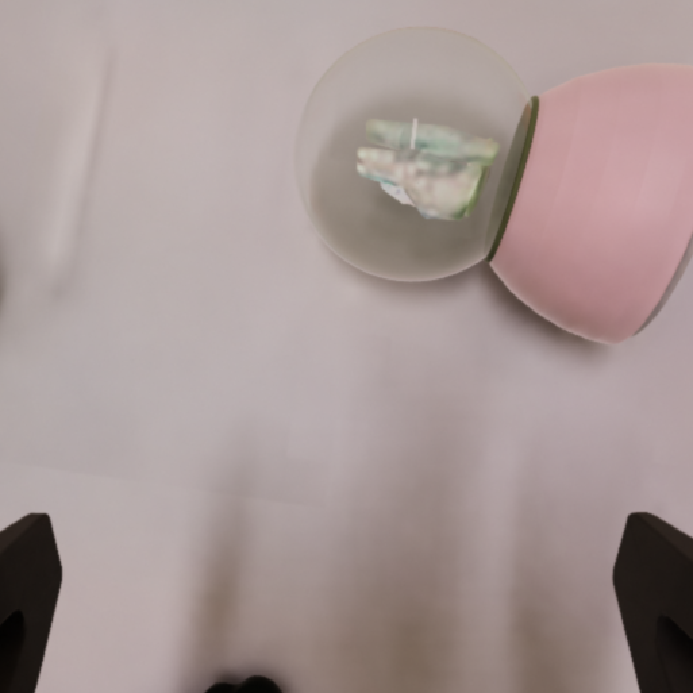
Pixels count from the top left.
In terms of distance to the camera, which is greater: point <47, 573> or the snow globe at <569, 243>?
Of point <47, 573> and the snow globe at <569, 243>, the one with the larger depth is the snow globe at <569, 243>.
Tell me which of point <662, 620> and point <541, 110> sits nearer to the lens.
In this photo, of point <662, 620> and point <541, 110>, the one closer to the camera is point <662, 620>.
distance from camera to point <518, 250>?
From where the picture was taken, point <518, 250> is about 214mm away.
Which is the closer of the two, point <509, 220> or point <635, 659>?
In the depth comparison of point <509, 220> and point <635, 659>, the closer one is point <635, 659>.
How much distance lies between point <47, 573> and the snow globe at <569, 243>, point to point?
The estimated distance from the snow globe at <569, 243> to point <47, 573> is 154mm.
